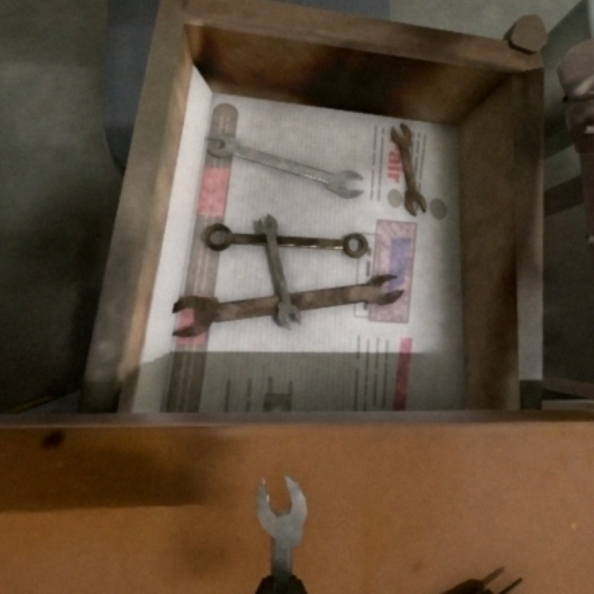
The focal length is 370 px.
<question>So how far away from us is the wooden tool drawer at pixel (266, 51) in this picture? Give it in meters.</question>
<answer>0.25 metres</answer>
<question>The thin ring spanner at pixel (337, 245): more than 0.7 metres from the lens or not?</question>
<answer>no</answer>
<question>Determine whether the bright medium spanner at pixel (333, 187) is positioned farther from the camera than the small spanner at pixel (281, 569).</question>
<answer>yes</answer>
<question>Is the large brown spanner at pixel (215, 312) out past 0.17 metres from the camera?</question>
<answer>yes</answer>
